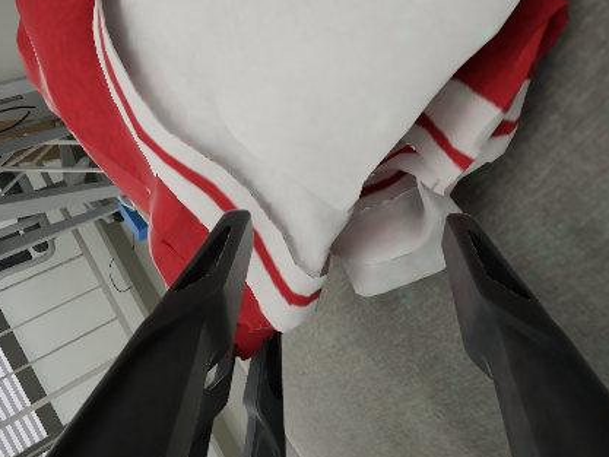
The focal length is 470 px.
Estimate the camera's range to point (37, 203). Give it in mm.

1118mm.

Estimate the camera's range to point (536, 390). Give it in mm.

61mm.

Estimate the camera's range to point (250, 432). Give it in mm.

147mm.

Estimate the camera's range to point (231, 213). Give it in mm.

95mm.

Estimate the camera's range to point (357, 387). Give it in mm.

286mm.

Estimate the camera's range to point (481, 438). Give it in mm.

212mm.

